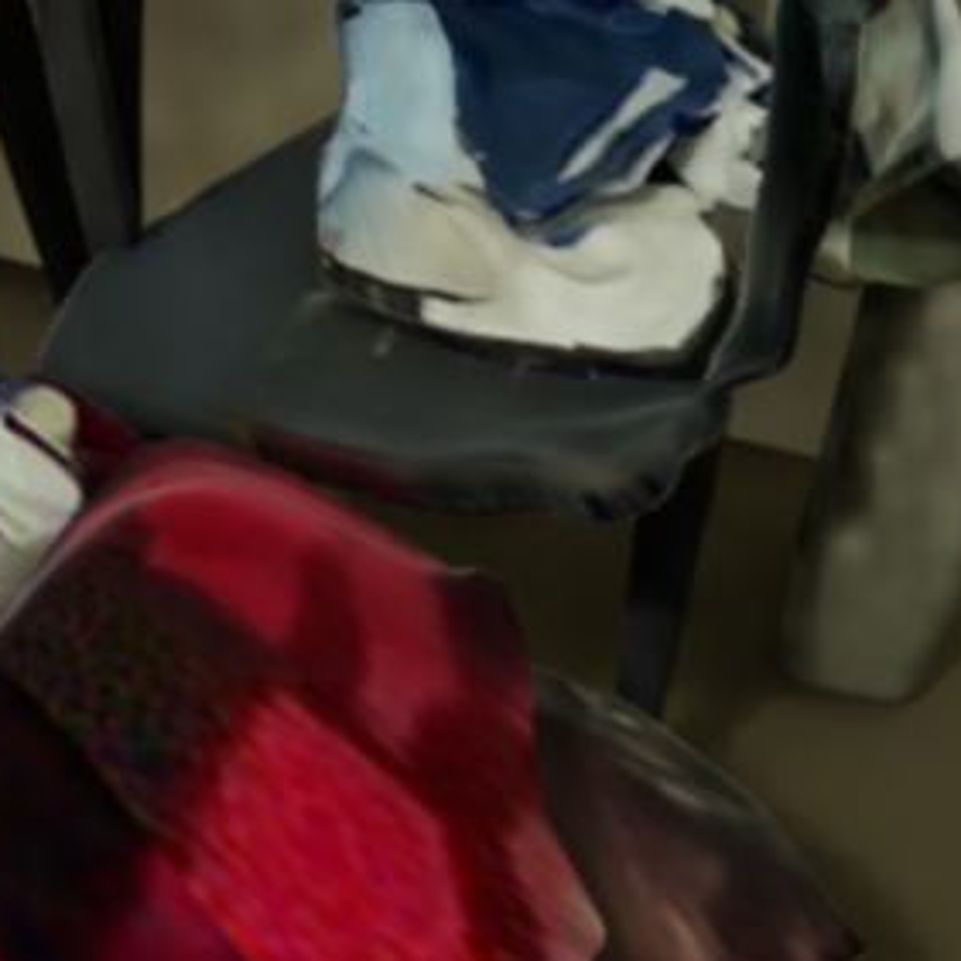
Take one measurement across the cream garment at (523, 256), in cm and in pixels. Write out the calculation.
Real size ≈ 25.8 cm
Edge pixels: (318, 222), (721, 289)
Apparent size = √((721 − 318)² + (289 − 222)²) = 409 px
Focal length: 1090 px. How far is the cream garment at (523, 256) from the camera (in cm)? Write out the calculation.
Depth = focal length × real size ÷ apparent size = 1090 × 25.8 ÷ 409 = 68.8 cm
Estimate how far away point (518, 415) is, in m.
0.60
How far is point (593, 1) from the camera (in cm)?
79.8
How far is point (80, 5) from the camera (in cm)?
61.4
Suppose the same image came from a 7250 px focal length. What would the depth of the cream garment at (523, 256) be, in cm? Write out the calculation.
Depth = focal length × real size ÷ apparent size = 7250 × 25.8 ÷ 409 = 457.3 cm
